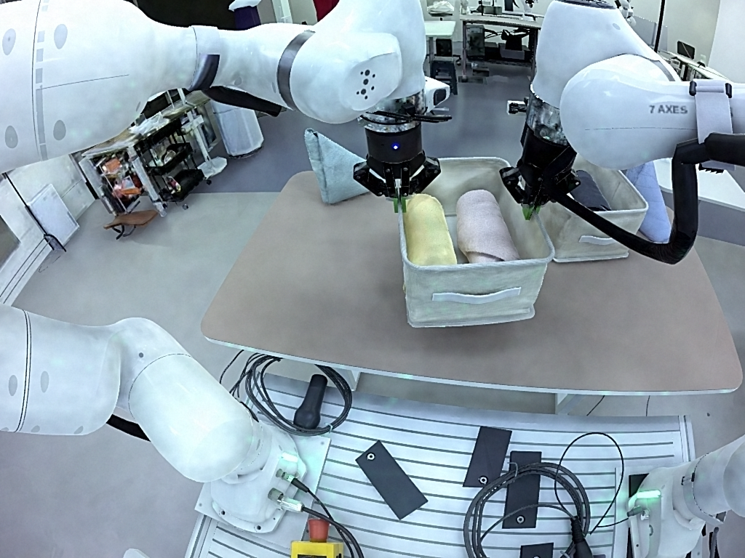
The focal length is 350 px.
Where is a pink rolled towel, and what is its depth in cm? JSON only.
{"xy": [479, 206], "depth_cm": 61.6}
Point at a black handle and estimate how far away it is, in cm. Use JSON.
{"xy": [308, 410], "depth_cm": 64.3}
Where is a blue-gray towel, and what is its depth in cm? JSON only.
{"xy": [336, 163], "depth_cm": 82.0}
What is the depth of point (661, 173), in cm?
91.8
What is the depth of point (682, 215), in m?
0.19
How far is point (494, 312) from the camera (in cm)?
54.4
